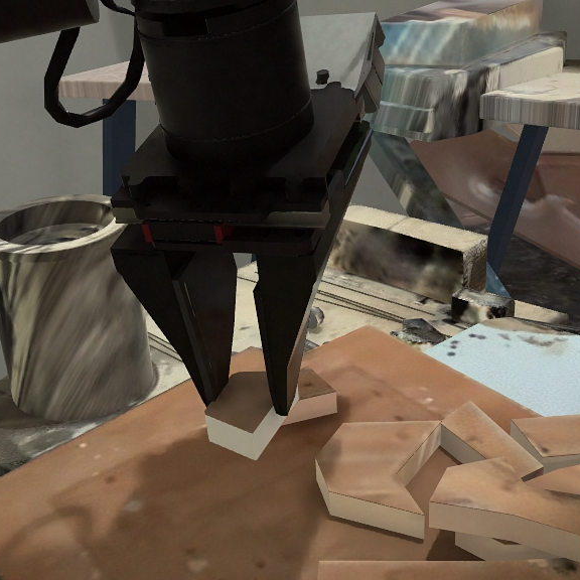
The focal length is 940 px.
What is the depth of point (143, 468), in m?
0.448
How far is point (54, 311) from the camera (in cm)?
62.9
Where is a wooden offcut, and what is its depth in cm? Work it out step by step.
Position in the image: (351, 462)
Endpoints: (315, 459), (413, 476)
Size in pixels = √((413 - 315)² + (476 - 459)²) = 99 px
Real size ≈ 4.5 cm
Distance = focal length × real size / size in pixels = 940 × 4.5 / 99 = 42.7 cm
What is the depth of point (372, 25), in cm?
39.2
